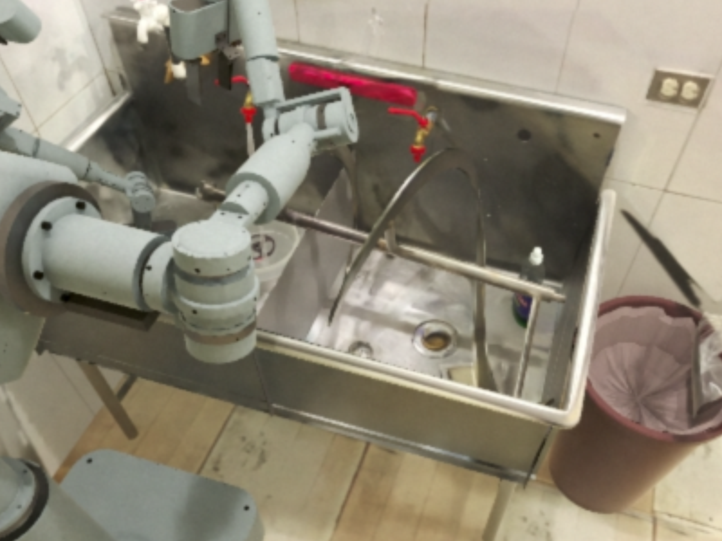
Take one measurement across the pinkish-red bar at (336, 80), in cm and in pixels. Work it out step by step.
Real span ≈ 31.1 cm
Endpoints: (289, 70), (416, 98)
Span in the image = √((416 − 289)² + (98 − 70)²) = 130 px
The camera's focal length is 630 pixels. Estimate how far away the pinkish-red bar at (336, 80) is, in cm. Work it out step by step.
Depth = focal length × real span ÷ span in the image = 630 × 31.1 ÷ 130 = 150.7 cm
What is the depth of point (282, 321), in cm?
142.6
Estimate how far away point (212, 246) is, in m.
0.682
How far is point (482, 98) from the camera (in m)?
1.416
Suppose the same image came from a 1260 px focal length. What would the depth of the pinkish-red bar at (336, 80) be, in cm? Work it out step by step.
Depth = focal length × real span ÷ span in the image = 1260 × 31.1 ÷ 130 = 301.4 cm
